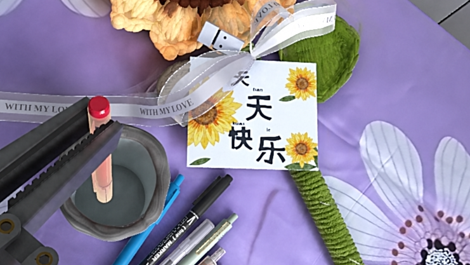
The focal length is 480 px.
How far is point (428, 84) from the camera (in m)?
0.484
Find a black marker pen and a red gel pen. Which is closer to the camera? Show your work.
Black marker pen: pixel (184, 226), depth ~ 38.8 cm
Red gel pen: pixel (97, 112), depth ~ 21.6 cm
Comparison: 21.6 < 38.8
Closer to the camera: red gel pen
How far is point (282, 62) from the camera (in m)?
0.415
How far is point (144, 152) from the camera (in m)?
0.323
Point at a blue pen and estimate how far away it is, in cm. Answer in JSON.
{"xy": [136, 243], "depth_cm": 37.8}
